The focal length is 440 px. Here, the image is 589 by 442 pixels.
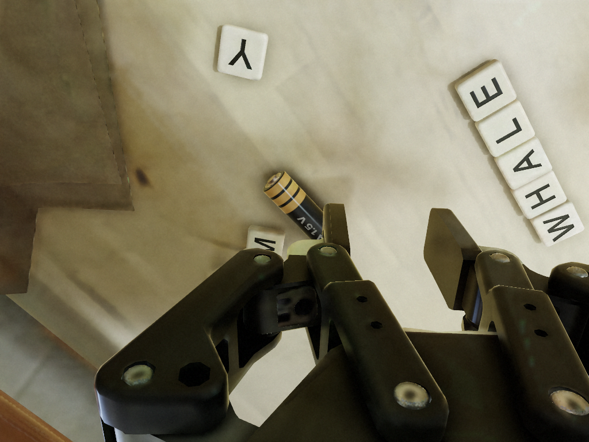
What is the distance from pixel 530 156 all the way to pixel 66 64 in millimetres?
209

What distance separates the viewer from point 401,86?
190 millimetres

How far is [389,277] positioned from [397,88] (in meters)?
0.102

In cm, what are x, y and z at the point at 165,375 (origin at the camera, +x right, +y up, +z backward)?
(-2.3, -2.8, -7.9)

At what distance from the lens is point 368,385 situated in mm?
75

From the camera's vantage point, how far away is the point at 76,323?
0.275 m

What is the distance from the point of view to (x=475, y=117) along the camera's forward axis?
189 mm

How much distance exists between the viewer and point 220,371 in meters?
0.080

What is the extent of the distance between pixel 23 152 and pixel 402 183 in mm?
186

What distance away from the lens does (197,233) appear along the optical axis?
23.5cm

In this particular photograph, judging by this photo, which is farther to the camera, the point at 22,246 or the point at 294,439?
the point at 22,246

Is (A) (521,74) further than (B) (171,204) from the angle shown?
No

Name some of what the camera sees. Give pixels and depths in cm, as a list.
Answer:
- battery (294, 199): 20.6 cm
- tile (513, 164): 19.8 cm

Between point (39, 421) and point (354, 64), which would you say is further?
point (354, 64)

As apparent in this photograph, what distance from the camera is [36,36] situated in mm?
188

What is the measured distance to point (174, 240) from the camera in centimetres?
23.8

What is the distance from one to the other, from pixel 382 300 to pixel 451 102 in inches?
5.05

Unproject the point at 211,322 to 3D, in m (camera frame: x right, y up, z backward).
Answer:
(-0.018, -0.022, -0.094)
